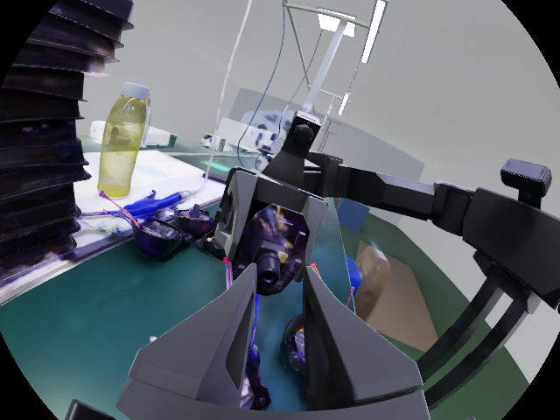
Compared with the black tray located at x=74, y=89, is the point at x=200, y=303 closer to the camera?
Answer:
Nope.
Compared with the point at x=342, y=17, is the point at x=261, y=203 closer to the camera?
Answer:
Yep.
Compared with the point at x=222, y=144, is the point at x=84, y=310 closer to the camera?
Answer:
Yep.
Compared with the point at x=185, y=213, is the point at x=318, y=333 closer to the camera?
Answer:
Yep.
